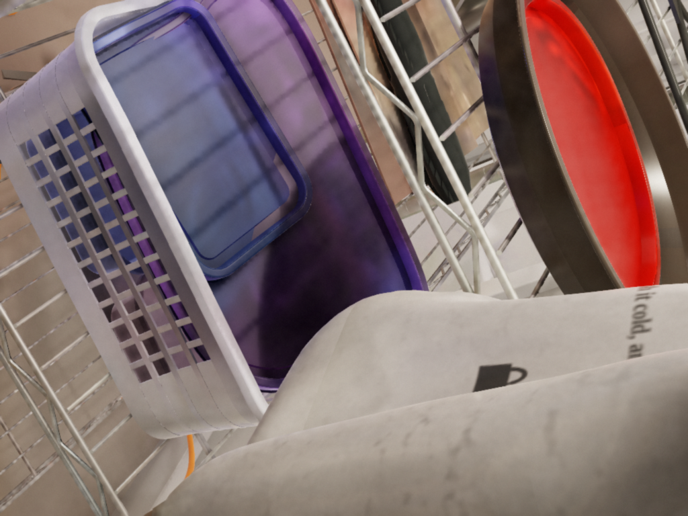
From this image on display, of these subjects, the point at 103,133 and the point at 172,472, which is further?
the point at 172,472

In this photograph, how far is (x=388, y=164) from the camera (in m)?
1.121

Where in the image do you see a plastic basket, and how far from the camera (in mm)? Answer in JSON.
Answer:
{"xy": [168, 410], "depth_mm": 697}

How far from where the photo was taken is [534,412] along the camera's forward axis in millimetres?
265

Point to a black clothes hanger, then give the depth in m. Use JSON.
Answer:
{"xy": [659, 41], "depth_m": 0.915}

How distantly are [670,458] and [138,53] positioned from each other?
1.670ft

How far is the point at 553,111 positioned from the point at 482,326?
21.5 centimetres

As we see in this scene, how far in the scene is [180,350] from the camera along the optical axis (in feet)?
2.215

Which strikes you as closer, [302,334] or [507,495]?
[507,495]

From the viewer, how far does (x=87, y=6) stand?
1.932 metres

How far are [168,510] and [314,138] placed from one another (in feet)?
1.465

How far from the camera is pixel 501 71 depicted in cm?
52.9

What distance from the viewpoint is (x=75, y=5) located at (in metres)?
1.907

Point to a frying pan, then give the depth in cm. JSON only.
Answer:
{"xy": [514, 76], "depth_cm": 52.0}

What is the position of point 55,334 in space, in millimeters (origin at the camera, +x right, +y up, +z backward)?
(-424, -113, -1624)

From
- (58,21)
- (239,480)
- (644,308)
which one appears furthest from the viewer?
(58,21)

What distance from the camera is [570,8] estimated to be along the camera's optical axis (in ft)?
2.224

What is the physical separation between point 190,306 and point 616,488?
43.9 centimetres

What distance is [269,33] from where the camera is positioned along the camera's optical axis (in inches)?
29.34

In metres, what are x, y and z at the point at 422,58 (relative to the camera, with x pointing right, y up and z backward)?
(0.081, 0.207, -1.146)
